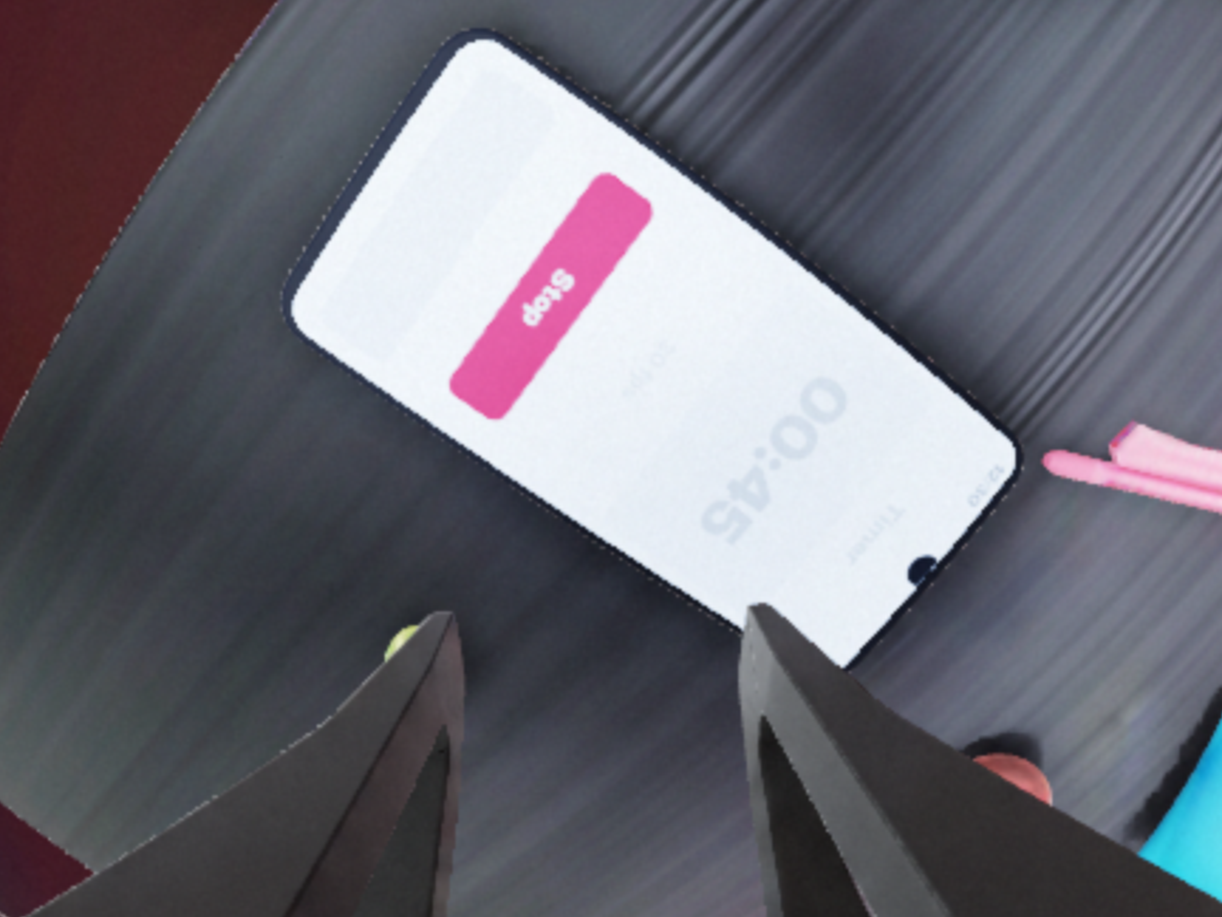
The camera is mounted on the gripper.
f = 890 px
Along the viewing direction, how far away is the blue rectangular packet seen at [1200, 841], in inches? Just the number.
6.8
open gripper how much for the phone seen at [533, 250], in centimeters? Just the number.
6.9
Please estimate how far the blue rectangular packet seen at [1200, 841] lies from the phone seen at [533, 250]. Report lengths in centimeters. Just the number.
23.9
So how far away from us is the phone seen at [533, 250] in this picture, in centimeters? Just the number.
16.1
